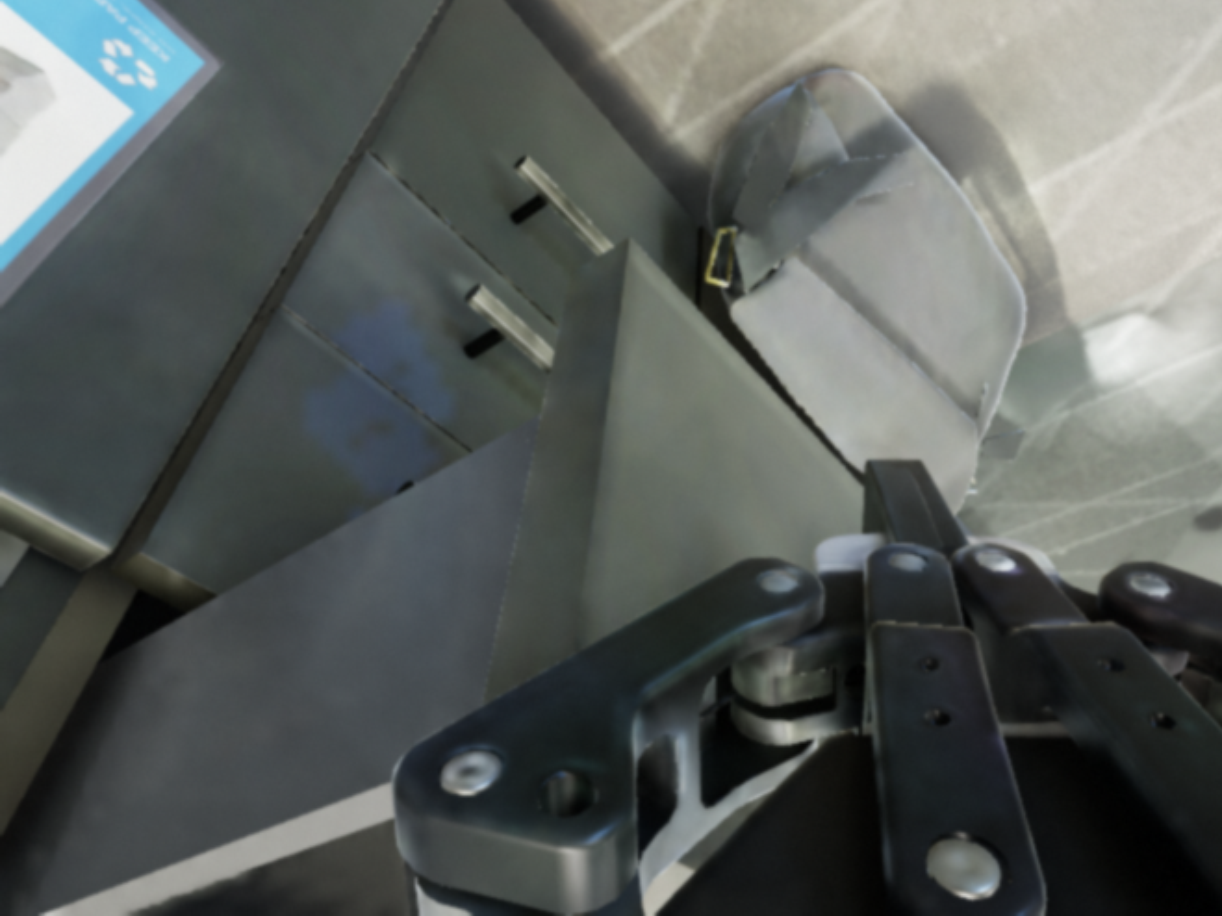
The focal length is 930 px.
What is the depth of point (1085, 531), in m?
1.392
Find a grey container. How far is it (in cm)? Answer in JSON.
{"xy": [844, 216], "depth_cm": 84.9}
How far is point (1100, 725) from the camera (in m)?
0.089
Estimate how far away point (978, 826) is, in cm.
7.6
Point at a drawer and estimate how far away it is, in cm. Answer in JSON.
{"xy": [410, 330], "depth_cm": 49.3}
